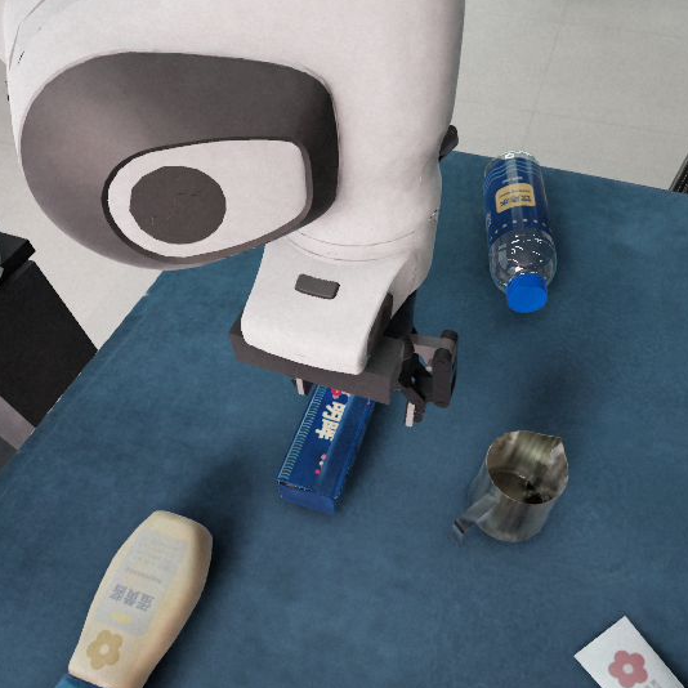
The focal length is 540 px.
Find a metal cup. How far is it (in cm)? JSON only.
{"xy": [523, 463], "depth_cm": 45.4}
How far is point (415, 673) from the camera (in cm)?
39.1
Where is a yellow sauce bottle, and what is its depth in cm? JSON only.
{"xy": [133, 594], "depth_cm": 38.2}
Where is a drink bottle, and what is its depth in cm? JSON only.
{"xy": [531, 250], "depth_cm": 53.8}
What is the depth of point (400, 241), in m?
0.258
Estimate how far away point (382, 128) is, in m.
0.206
